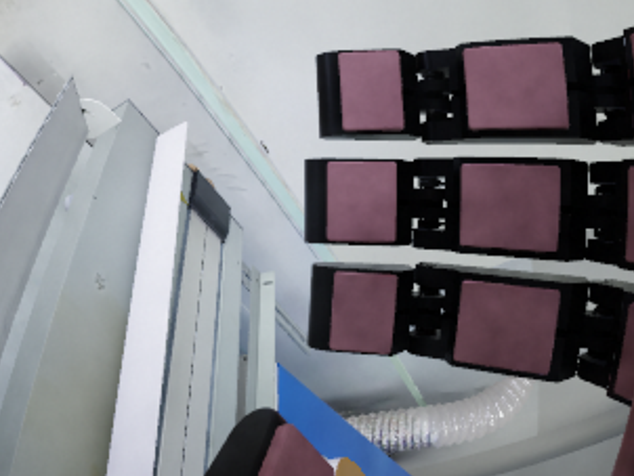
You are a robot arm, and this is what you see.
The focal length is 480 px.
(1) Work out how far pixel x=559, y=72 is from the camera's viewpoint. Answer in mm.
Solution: 116 millimetres, roughly.
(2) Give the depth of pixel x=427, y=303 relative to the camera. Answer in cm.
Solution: The depth is 14.7 centimetres.
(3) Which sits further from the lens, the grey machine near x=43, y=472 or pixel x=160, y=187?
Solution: Pixel x=160, y=187 sits farther back.
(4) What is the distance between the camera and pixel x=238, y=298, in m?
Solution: Its depth is about 0.692 metres.
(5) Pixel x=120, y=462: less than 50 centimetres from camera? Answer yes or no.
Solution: yes
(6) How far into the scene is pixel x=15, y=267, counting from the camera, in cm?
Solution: Depth: 36.7 centimetres.
